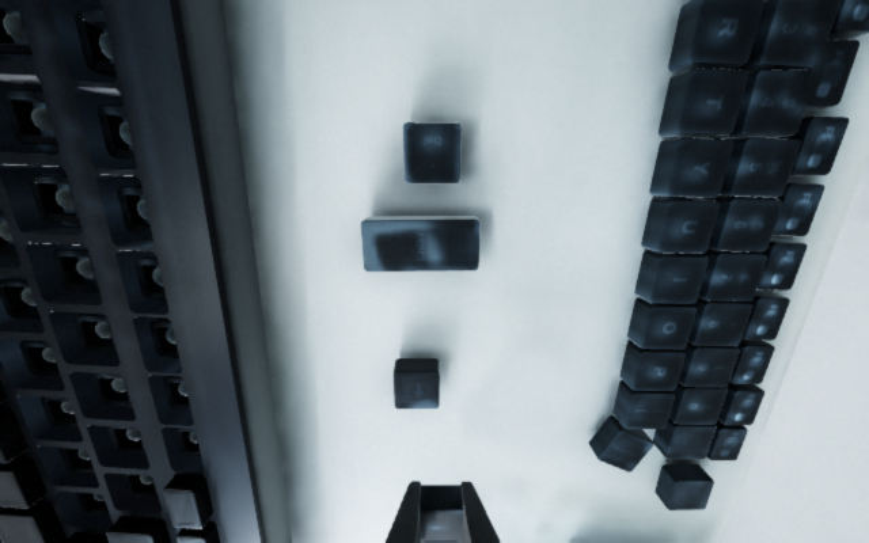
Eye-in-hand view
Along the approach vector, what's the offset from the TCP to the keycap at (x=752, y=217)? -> 2.0 cm
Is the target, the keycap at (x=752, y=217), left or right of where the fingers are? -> Right
